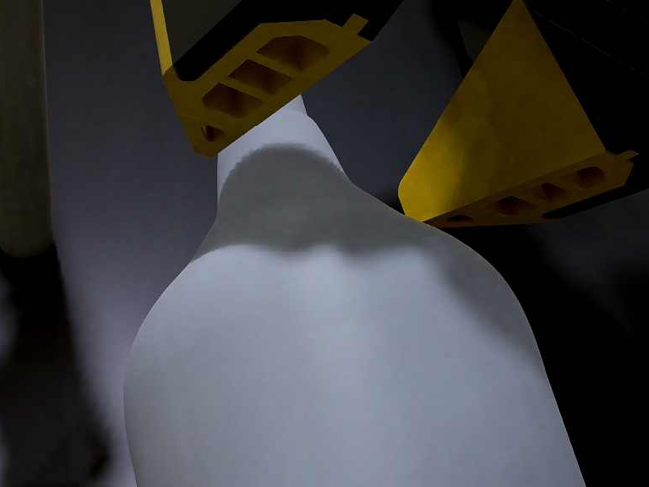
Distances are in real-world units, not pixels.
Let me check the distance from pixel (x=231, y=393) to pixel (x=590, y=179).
Roughly 4.5 inches.
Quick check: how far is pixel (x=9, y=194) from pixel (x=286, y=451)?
Roughly 5.5 inches.
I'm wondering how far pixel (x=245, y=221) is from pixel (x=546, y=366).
Roughly 4.6 inches.
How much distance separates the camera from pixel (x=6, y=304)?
Roughly 10.5 inches.
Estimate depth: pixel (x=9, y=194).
Roughly 10.1 inches.
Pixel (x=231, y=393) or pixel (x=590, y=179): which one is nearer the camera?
Pixel (x=231, y=393).
